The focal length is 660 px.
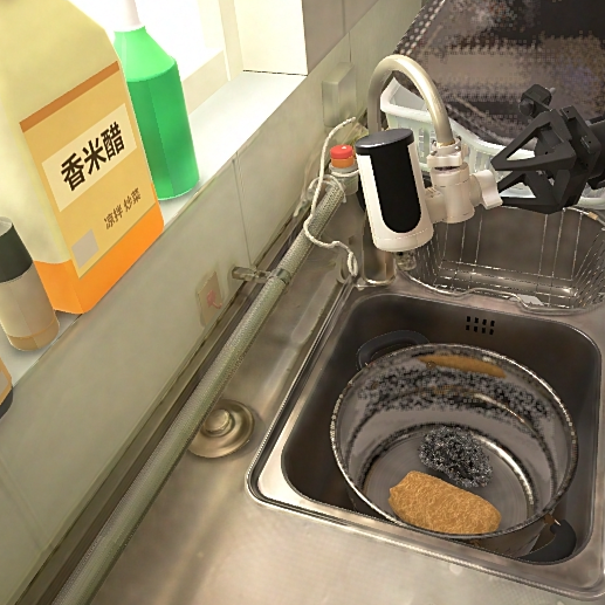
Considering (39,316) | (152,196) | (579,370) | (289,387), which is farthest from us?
(579,370)

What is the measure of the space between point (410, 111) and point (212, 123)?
0.35 meters

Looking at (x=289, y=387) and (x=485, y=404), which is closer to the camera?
(x=289, y=387)

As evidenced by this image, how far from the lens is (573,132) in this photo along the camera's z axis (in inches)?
27.17

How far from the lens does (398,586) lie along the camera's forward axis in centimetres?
62.4

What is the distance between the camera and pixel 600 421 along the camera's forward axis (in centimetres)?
74.8

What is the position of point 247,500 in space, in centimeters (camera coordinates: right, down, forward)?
(-5.8, 20.8, 70.9)

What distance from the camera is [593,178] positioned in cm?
72.8

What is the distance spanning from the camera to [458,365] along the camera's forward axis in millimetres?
929

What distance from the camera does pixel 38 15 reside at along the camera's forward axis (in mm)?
505

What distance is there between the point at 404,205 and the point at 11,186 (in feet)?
1.21

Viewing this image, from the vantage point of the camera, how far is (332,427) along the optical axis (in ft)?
2.71

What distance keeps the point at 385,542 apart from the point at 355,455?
26.6cm

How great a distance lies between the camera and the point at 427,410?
0.98 m

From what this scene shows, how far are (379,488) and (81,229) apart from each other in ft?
1.86

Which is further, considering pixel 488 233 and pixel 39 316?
pixel 488 233

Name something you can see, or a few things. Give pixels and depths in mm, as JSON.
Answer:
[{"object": "small spice bottle", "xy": [32, 314], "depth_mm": 552}, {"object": "tap", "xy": [380, 169], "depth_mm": 670}, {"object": "gray steel wool scrubber", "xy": [442, 448], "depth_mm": 929}]

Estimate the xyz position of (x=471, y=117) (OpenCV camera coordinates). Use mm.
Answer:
(266, -292, 1031)
